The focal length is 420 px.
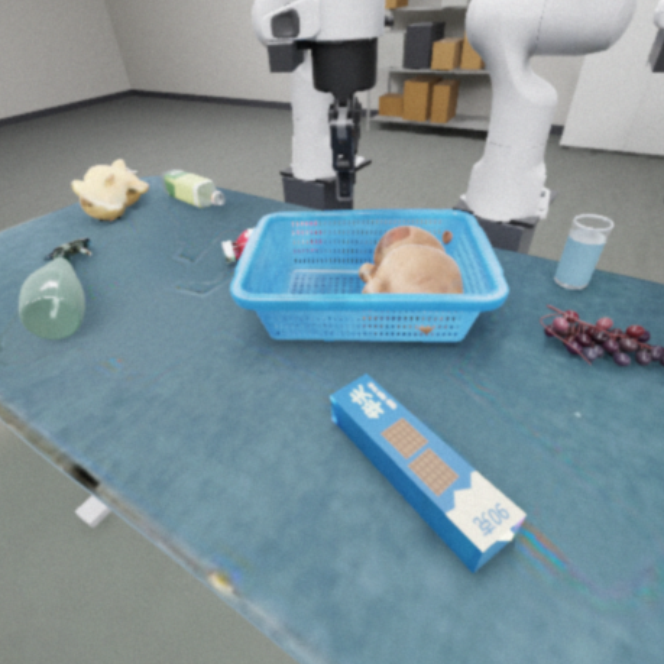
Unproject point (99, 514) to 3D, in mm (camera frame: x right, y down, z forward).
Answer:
(-643, 505, 1146)

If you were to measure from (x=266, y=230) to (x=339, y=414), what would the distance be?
347mm

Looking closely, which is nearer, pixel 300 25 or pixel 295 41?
pixel 300 25

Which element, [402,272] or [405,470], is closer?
[405,470]

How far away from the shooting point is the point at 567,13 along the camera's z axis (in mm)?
664

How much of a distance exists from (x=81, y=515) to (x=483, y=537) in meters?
1.20

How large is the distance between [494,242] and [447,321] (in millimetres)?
446

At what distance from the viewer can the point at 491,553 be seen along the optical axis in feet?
1.16

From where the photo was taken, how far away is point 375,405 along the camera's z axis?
1.478 feet

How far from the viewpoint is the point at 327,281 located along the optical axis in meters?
0.72

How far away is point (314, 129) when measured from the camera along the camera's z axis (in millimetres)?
1044

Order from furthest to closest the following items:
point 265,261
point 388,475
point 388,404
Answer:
point 265,261
point 388,404
point 388,475

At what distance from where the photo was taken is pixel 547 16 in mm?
676

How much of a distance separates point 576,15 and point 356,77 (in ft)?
1.48

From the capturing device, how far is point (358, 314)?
1.783ft

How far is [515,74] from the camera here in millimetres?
738

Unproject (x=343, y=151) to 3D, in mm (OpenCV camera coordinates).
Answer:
(14, -208, 489)
